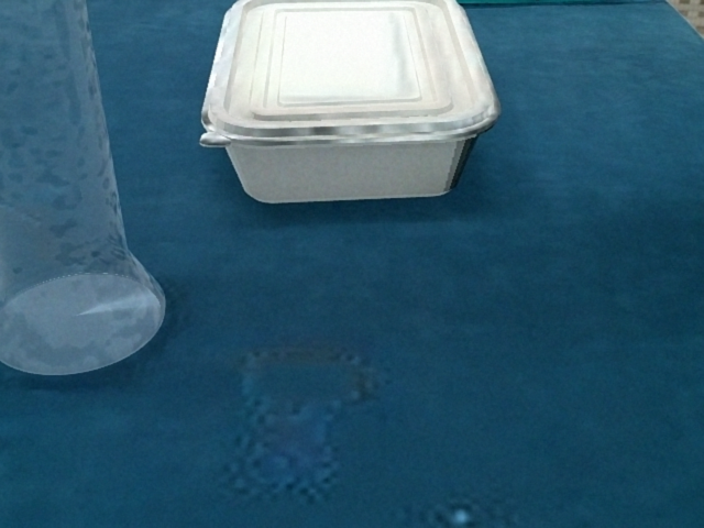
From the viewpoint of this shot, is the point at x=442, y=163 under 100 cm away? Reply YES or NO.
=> YES
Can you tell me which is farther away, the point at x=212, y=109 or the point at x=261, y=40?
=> point at x=261, y=40
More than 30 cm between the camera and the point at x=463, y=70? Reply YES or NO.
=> YES
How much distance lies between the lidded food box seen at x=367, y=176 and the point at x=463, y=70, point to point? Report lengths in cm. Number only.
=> 7.6
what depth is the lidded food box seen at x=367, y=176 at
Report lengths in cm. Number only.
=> 43.3
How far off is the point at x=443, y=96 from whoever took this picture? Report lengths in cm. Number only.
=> 43.9
